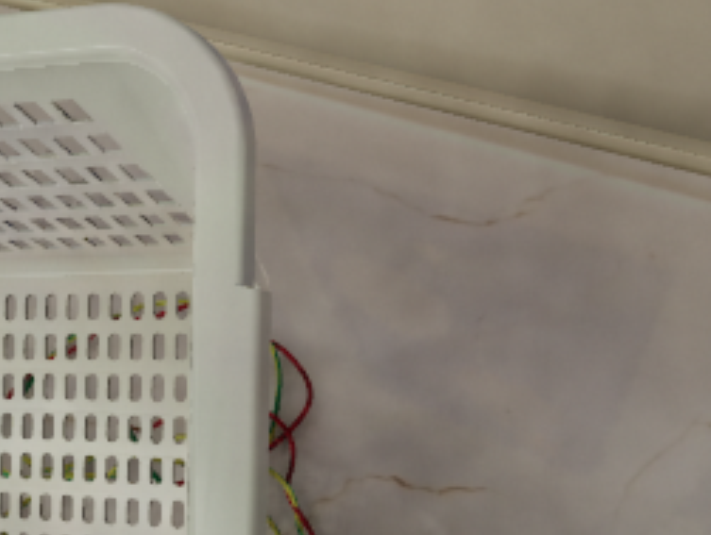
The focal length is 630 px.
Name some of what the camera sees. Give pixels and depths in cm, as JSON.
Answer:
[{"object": "white basket", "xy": [194, 106], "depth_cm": 14.2}]

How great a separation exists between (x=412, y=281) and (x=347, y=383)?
0.248 ft

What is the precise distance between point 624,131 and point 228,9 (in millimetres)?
316

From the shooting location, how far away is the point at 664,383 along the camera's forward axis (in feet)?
1.030

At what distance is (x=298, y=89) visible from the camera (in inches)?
19.93

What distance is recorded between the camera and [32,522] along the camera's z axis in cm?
24.5

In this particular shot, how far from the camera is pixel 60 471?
0.246m

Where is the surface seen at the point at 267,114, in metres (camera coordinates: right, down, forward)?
(-0.063, -0.109, 0.498)

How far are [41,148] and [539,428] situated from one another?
0.441 m

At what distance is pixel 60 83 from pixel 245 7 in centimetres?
39.1

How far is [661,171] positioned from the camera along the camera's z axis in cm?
39.1

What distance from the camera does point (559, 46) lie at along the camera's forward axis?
39.6 centimetres

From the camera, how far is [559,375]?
32.9 centimetres

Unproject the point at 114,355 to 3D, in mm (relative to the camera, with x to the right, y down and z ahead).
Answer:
(-150, 58, 402)

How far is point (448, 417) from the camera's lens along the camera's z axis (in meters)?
0.329
